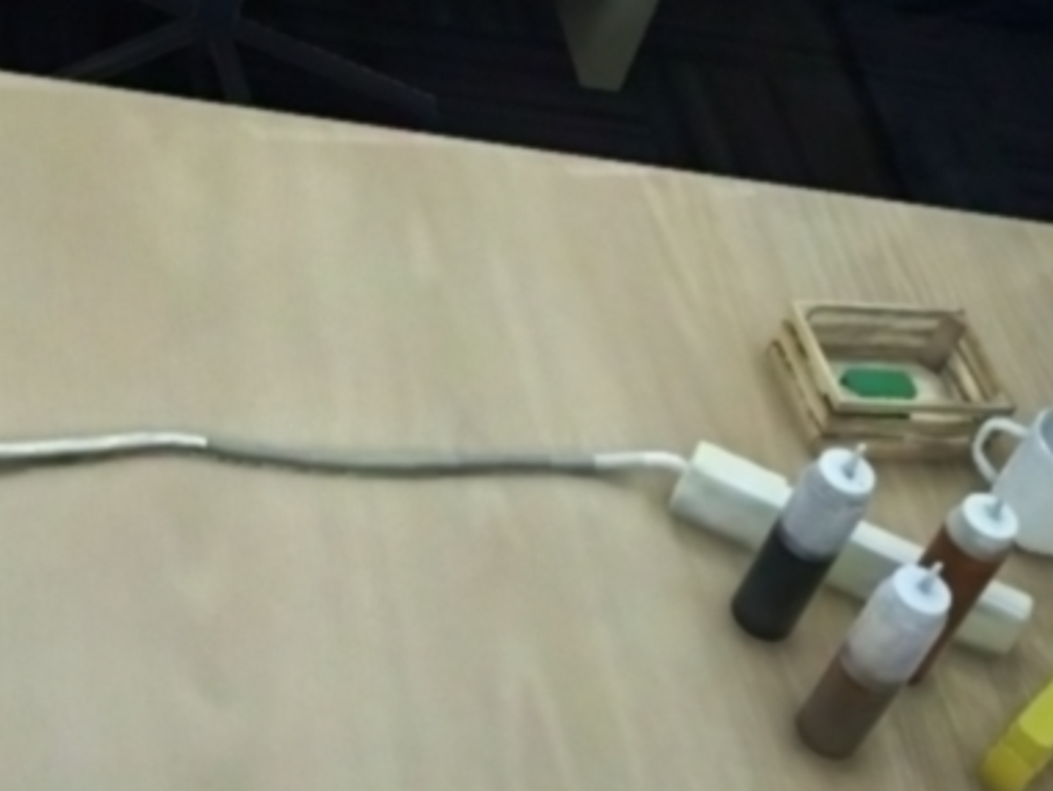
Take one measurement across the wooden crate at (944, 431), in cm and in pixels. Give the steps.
Real size ≈ 17.9 cm
Edge pixels: (774, 375), (1005, 386)
Size in pixels = √((1005 - 774)² + (386 - 375)²) = 231 px
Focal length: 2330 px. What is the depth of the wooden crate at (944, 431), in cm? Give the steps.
Depth = focal length × real size / size in pixels = 2330 × 17.9 / 231 = 180.5 cm
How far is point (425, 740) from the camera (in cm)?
145.1
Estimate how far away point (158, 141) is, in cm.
179.4
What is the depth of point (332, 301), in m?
1.723
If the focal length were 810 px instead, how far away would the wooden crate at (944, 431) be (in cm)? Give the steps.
Depth = focal length × real size / size in pixels = 810 × 17.9 / 231 = 62.8 cm
